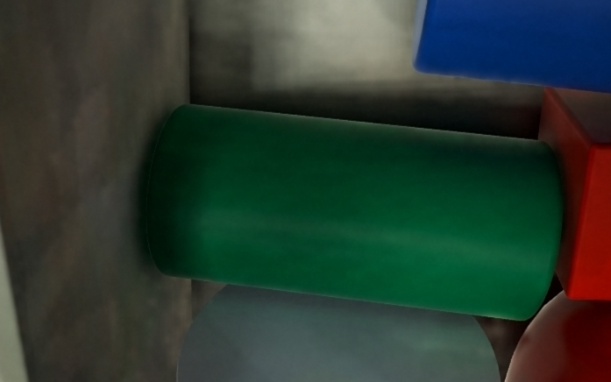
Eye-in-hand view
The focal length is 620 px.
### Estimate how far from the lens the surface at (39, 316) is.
6.7 cm.

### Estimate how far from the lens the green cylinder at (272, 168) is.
9.1 cm.

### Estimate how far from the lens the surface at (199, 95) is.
11.4 cm.

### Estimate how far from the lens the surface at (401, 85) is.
10.8 cm.

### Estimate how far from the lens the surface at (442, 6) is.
7.5 cm.

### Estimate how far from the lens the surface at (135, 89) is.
8.8 cm.

